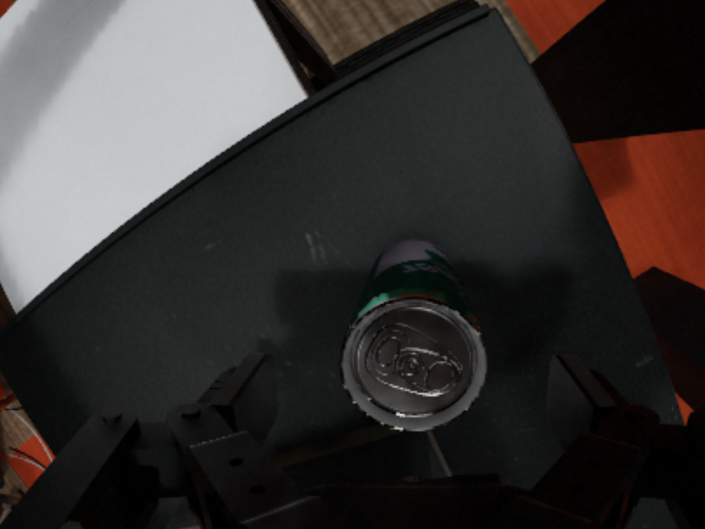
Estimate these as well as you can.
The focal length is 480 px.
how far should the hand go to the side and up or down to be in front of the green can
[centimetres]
right: 0.0 and up: 0.9
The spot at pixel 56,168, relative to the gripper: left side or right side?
left
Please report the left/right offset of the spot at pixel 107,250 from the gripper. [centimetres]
left: 21.1
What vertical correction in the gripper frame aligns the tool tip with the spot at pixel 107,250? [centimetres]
up: 1.5
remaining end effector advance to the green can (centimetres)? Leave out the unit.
1.8
